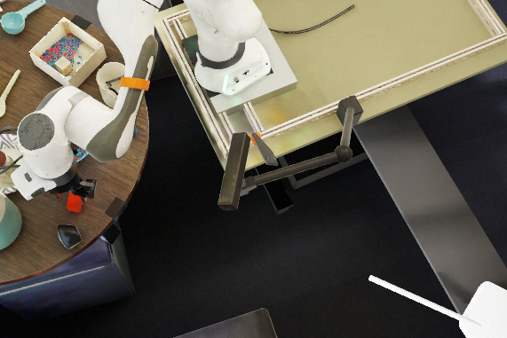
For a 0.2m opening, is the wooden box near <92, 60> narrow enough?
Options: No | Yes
Yes
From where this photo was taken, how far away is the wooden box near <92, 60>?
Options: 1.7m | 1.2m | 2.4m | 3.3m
1.7m
